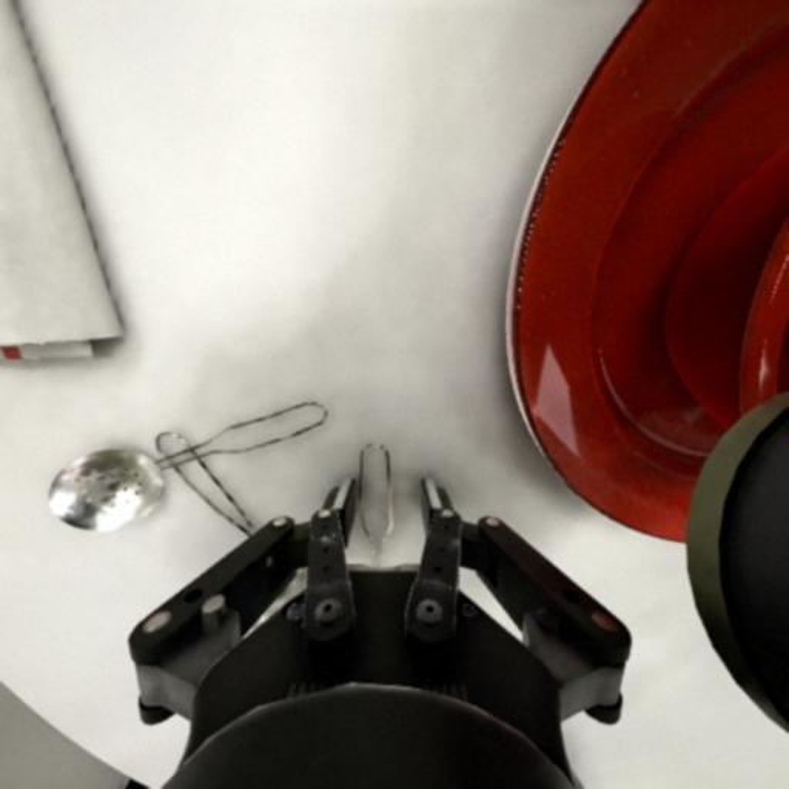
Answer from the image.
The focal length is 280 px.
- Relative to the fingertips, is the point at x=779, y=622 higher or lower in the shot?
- Lower
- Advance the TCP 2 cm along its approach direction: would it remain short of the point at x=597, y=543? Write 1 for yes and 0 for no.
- 0
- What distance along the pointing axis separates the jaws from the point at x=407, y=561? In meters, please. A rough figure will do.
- About 0.01 m
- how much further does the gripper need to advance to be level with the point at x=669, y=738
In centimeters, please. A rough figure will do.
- About 4 cm
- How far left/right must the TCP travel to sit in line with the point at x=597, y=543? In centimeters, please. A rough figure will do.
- 14 cm to the right
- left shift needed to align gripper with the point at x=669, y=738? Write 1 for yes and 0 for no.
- 0
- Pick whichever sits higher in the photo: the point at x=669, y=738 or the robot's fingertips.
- The robot's fingertips
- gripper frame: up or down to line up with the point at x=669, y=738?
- Down
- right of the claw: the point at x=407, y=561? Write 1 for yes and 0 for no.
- 1
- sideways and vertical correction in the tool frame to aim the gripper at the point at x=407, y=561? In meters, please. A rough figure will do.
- 0.01 m to the right; 0.06 m down
